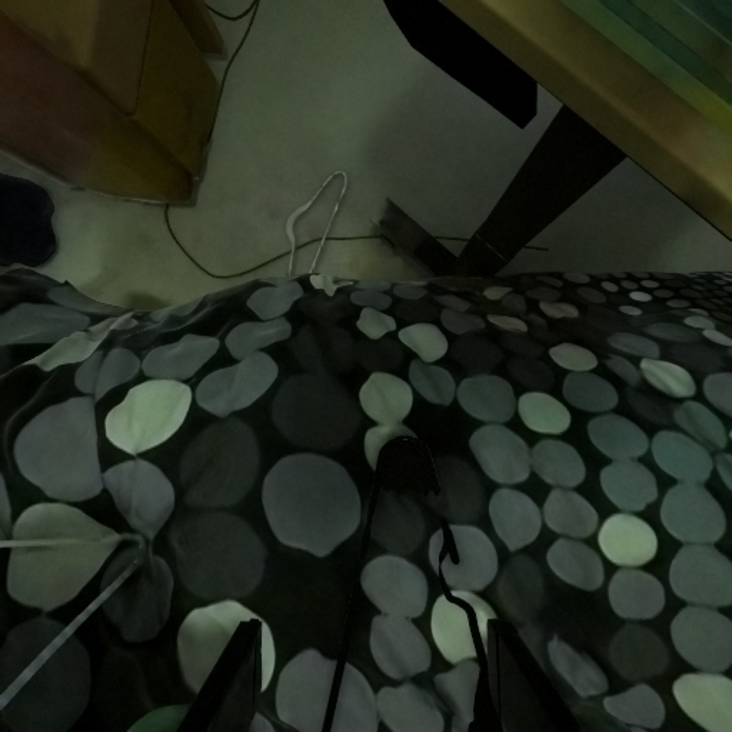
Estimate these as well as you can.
* **camera-to-white wire rack at (x=10, y=695) distance (cm):** 17.9
* **estimated depth of the surface at (x=355, y=629) (cm):** 26.1
* **depth of the surface at (x=605, y=243) (cm):** 99.8
* **depth to the surface at (x=19, y=699) (cm):** 26.6
* **distance from camera to the surface at (x=65, y=245) (cm):** 112.7
